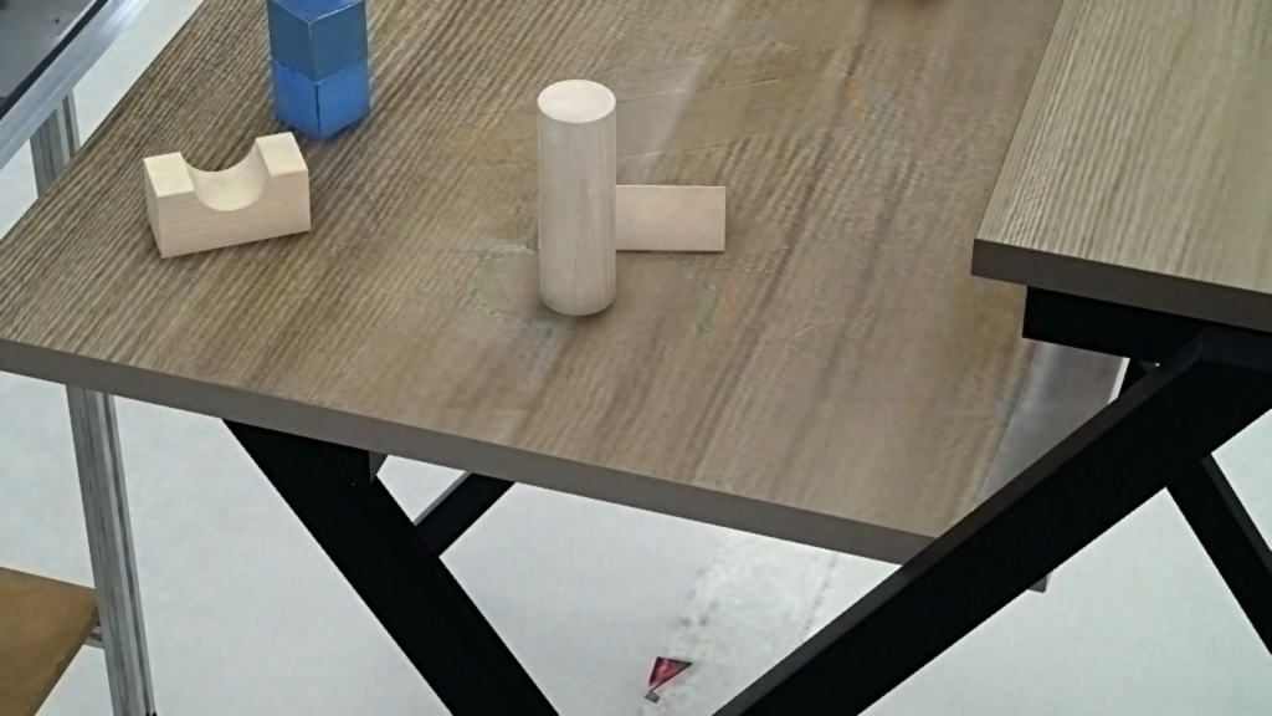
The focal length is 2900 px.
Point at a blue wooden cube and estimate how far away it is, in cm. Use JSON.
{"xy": [333, 106], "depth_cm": 121.6}
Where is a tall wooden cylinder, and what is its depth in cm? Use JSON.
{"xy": [564, 282], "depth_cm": 111.6}
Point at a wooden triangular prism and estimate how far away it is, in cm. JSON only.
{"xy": [701, 229], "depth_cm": 115.7}
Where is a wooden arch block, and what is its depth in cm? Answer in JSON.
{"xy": [262, 179], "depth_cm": 115.4}
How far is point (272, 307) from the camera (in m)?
1.129
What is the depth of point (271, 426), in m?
1.096
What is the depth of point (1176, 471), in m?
0.949
